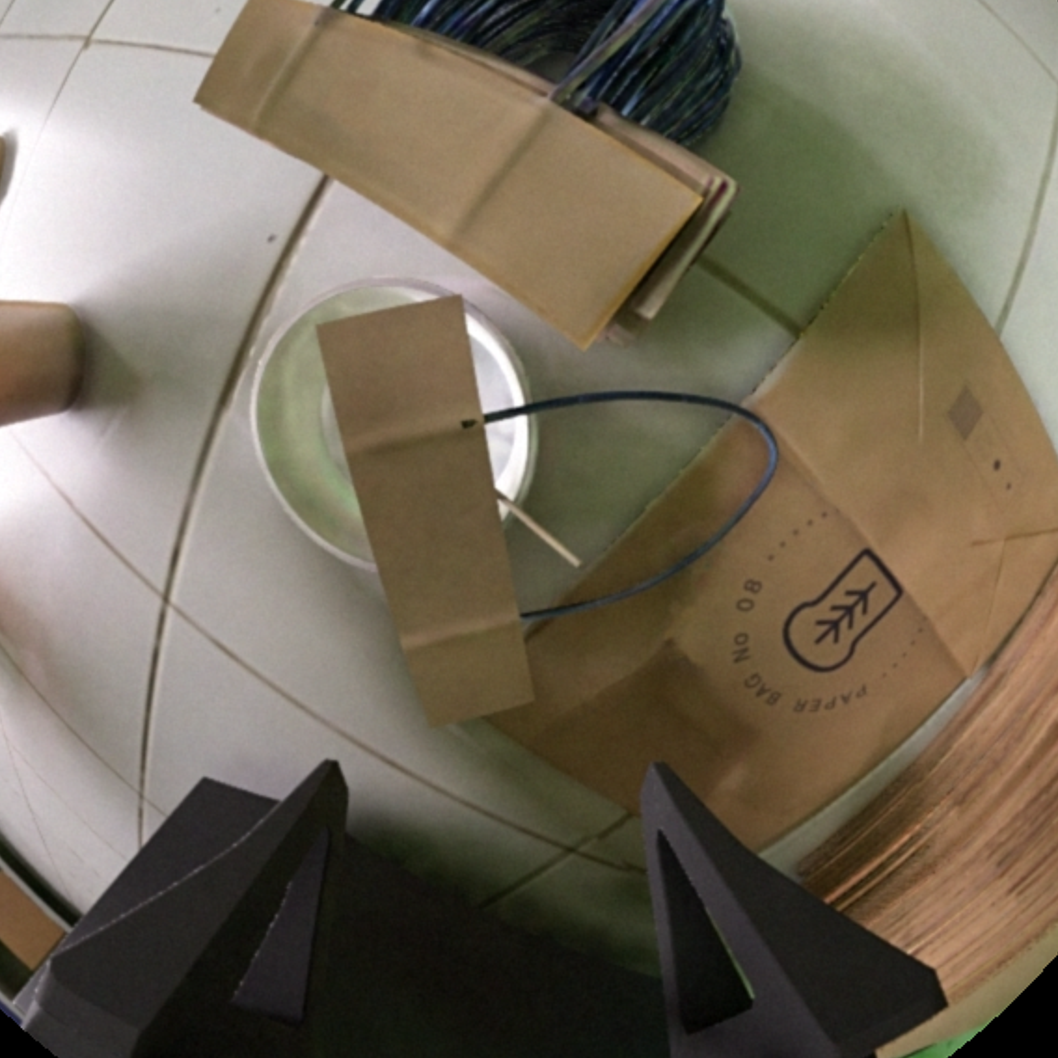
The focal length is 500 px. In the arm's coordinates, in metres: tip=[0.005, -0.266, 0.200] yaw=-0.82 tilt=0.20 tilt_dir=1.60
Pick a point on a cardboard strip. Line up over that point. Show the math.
Cardboard strip: pixel (421, 542)
Going straight down, the gripper lands at: (542, 562)
Offset right in the image ≈ -0.036 m
Offset up in the image ≈ 0.027 m
Image right, in the arm's axes = (cos(yaw), sin(yaw)) = (cos(-0.82), sin(-0.82)) = (0.682, -0.731)
Image up, in the arm's axes = (-sin(yaw), cos(yaw)) = (0.731, 0.682)
Move = offset right * image right + offset up * image up = -0.036 * (0.682, -0.731) + 0.027 * (0.731, 0.682) = (-0.005, 0.045) m
New position = tip + move = (0.005, -0.266) + (-0.005, 0.045) = (0.000, -0.221) m
Length of the move = sqrt((-0.005)^2 + 0.045^2) = 0.045 m
Already lined up (within 0.02 m)? 0.045 >= 0.02, so no
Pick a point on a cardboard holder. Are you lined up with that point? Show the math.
Cardboard holder: pixel (719, 203)
Going straight down, the gripper lands at: (542, 562)
Offset right in the image ≈ 0.049 m
Offset up in the image ≈ 0.128 m
Image right, in the arm's axes = (cos(yaw), sin(yaw)) = (cos(-0.82), sin(-0.82)) = (0.682, -0.731)
Image up, in the arm's axes = (-sin(yaw), cos(yaw)) = (0.731, 0.682)
Move = offset right * image right + offset up * image up = 0.049 * (0.682, -0.731) + 0.128 * (0.731, 0.682) = (0.127, 0.051) m
New position = tip + move = (0.005, -0.266) + (0.127, 0.051) = (0.132, -0.215) m
Length of the move = sqrt(0.127^2 + 0.051^2) = 0.137 m
Lined up (within 0.02 m)? 0.137 >= 0.02, so no
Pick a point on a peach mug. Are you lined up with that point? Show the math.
Peach mug: pixel (28, 347)
Going straight down, the gripper lands at: (542, 562)
Offset right in the image ≈ -0.281 m
Offset up in the image ≈ 0.114 m
Image right, in the arm's axes = (cos(yaw), sin(yaw)) = (cos(-0.82), sin(-0.82)) = (0.682, -0.731)
Image up, in the arm's axes = (-sin(yaw), cos(yaw)) = (0.731, 0.682)
Move = offset right * image right + offset up * image up = -0.281 * (0.682, -0.731) + 0.114 * (0.731, 0.682) = (-0.108, 0.283) m
New position = tip + move = (0.005, -0.266) + (-0.108, 0.283) = (-0.103, 0.017) m
Length of the move = sqrt((-0.108)^2 + 0.283^2) = 0.303 m
Lined up (within 0.02 m)? 0.303 >= 0.02, so no
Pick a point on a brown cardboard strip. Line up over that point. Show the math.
Brown cardboard strip: pixel (522, 159)
Going straight down, the gripper lands at: (542, 562)
Offset right in the image ≈ 0.000 m
Offset up in the image ≈ 0.135 m
Image right, in the arm's axes = (cos(yaw), sin(yaw)) = (cos(-0.82), sin(-0.82)) = (0.682, -0.731)
Image up, in the arm's axes = (-sin(yaw), cos(yaw)) = (0.731, 0.682)
Move = offset right * image right + offset up * image up = 0.000 * (0.682, -0.731) + 0.135 * (0.731, 0.682) = (0.099, 0.092) m
New position = tip + move = (0.005, -0.266) + (0.099, 0.092) = (0.104, -0.174) m
Length of the move = sqrt(0.099^2 + 0.092^2) = 0.135 m
Already lined up (within 0.02 m)? 0.135 >= 0.02, so no
